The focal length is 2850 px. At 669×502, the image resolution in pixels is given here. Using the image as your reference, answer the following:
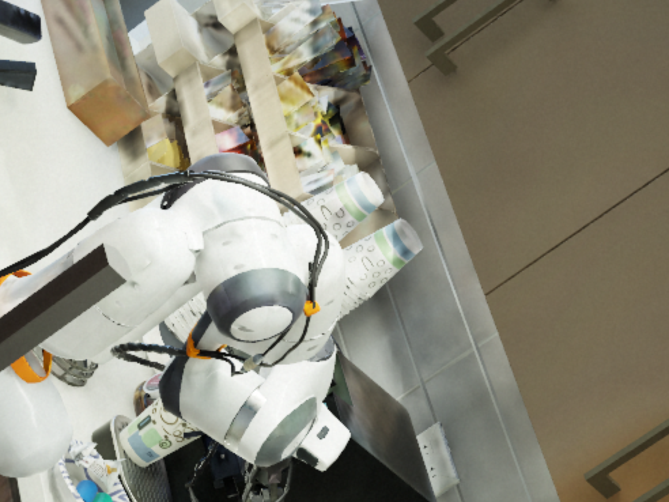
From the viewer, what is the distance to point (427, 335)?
441.4 centimetres

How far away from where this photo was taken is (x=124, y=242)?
9.988ft

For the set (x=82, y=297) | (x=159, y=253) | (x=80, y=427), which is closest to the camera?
(x=82, y=297)

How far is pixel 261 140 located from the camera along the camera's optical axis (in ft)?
15.001

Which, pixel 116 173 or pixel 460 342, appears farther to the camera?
pixel 116 173

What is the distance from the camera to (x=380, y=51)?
15.911ft

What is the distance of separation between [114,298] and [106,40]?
1.884 metres

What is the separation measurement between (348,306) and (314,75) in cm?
48.7

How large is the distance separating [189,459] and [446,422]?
450 millimetres

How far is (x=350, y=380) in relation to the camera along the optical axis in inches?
158.45

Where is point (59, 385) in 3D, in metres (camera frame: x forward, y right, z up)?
(4.032, -0.389, -0.190)

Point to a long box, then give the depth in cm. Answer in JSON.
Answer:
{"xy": [99, 29], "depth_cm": 489.2}

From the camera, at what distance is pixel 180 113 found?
4.900 m

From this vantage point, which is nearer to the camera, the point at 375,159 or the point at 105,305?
the point at 105,305

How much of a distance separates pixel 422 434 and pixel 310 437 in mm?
778

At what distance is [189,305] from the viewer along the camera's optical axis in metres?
4.453

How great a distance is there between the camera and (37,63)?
4737 mm

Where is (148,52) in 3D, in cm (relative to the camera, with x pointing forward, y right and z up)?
(498.0, -32.4, 34.7)
